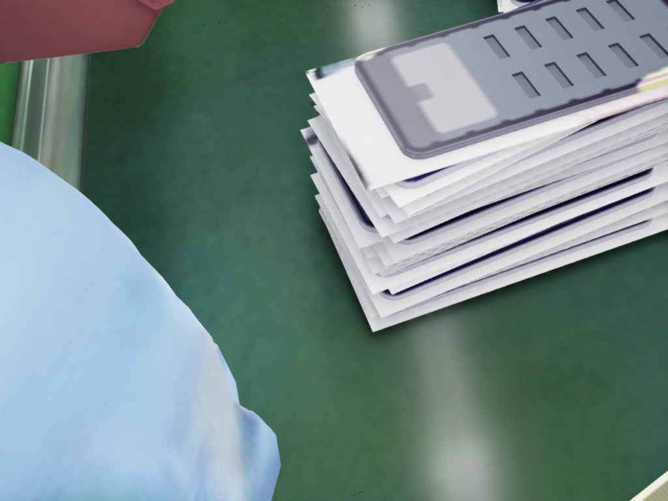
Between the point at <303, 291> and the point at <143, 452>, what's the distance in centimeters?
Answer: 28.9 centimetres
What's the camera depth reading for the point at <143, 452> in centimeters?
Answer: 22.7 centimetres
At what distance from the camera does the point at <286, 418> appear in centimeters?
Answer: 47.1 centimetres
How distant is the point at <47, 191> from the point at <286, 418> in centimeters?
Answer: 26.8 centimetres
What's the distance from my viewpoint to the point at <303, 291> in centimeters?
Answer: 51.3 centimetres
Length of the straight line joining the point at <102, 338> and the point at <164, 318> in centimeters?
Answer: 2.4 centimetres
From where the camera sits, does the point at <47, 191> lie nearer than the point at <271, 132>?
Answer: yes
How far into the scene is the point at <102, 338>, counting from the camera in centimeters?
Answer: 22.3 centimetres
